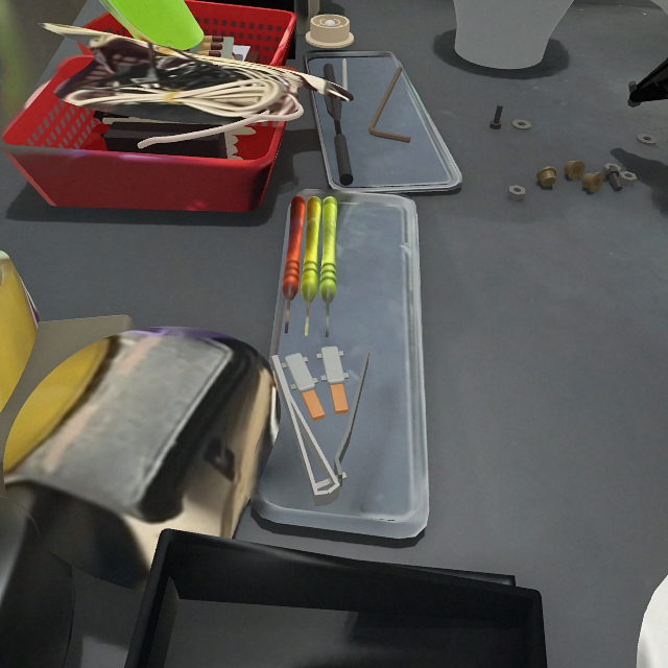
depth of the yellow-green precision screwdriver located at (x=307, y=269)	34.0 centimetres
lens-to-brown hex key located at (x=388, y=93) distance	51.6 centimetres
the spot at (x=527, y=121) z-depth	49.5 centimetres
Euclidean distance the yellow-green precision screwdriver located at (x=307, y=269) to the brown hex key located at (x=388, y=93)	26.0 centimetres
estimated depth of the spot at (x=220, y=663)	18.3 centimetres
the spot at (x=511, y=595) distance from the spot at (x=220, y=663)	9.6 centimetres
the spot at (x=140, y=618) distance from viewpoint	15.2 centimetres
greater camera distance (the spot at (x=317, y=321), the spot at (x=511, y=595))	the spot at (x=317, y=321)
